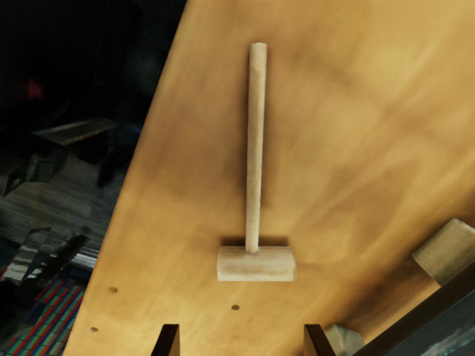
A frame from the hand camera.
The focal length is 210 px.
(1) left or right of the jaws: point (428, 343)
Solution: right
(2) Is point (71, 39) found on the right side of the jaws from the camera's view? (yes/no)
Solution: no
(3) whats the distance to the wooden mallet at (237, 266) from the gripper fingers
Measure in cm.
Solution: about 6.8 cm
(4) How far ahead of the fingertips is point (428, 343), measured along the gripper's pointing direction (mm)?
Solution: about 59 mm
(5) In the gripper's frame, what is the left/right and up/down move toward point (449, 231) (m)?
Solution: 0.176 m to the right, 0.025 m up
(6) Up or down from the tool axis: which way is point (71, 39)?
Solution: up
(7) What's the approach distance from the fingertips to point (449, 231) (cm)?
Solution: about 7.9 cm
